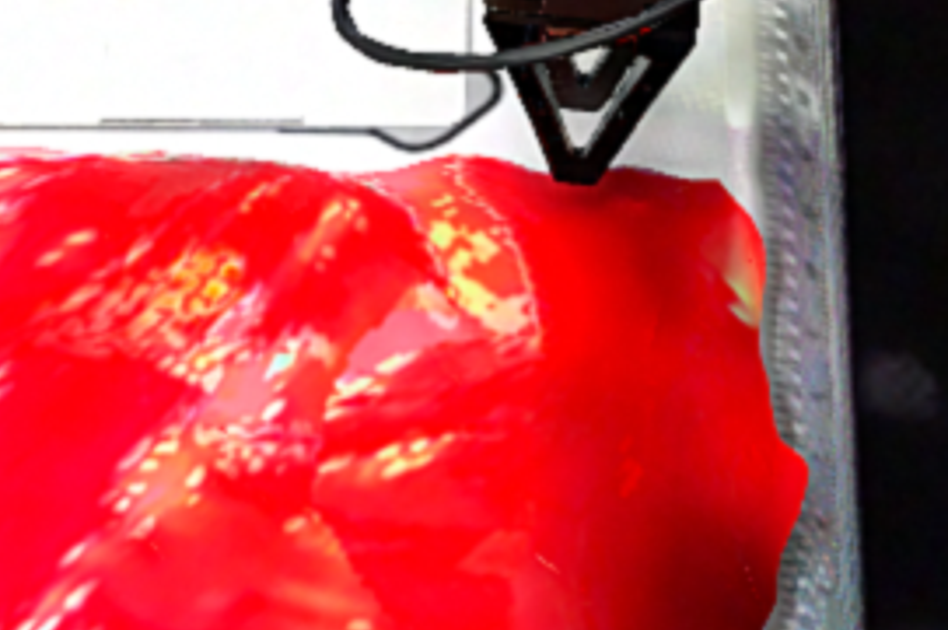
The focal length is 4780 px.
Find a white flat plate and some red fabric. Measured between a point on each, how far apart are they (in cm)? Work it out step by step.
White flat plate: at (211, 78), depth ≈ 160.0 cm
Red fabric: at (425, 456), depth ≈ 146.1 cm
Difference across the image ≈ 13.4 cm
Depth difference = 160.0 - 146.1 = 13.9 cm
Straight-line distance = √(difference across the image² + depth difference²) = √(13.4² + 13.9²) = 19.3 cm
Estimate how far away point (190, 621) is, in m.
1.417
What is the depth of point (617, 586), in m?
1.424
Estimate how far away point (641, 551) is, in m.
1.433
